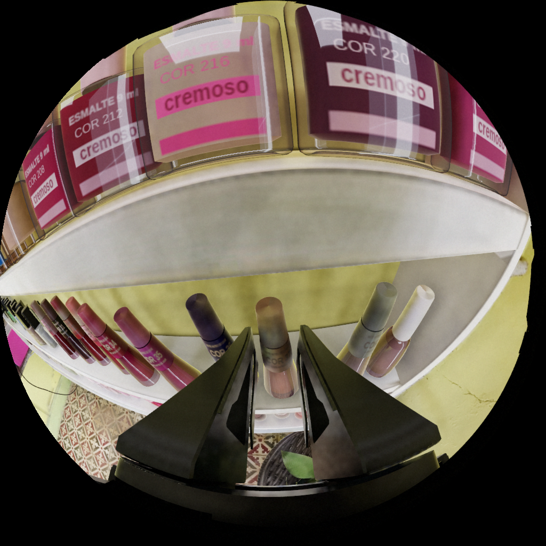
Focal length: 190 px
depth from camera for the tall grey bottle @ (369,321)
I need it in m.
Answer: Estimated at 0.077 m.
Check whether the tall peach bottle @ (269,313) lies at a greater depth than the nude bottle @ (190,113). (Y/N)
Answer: Y
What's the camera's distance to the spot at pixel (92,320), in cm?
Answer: The spot at pixel (92,320) sits about 7.9 cm away.
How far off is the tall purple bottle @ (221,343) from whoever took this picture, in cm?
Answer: 8.7 cm, roughly.
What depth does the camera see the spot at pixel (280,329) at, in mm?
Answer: It's roughly 72 mm from the lens.
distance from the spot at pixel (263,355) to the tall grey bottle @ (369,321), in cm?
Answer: ~5.4 cm
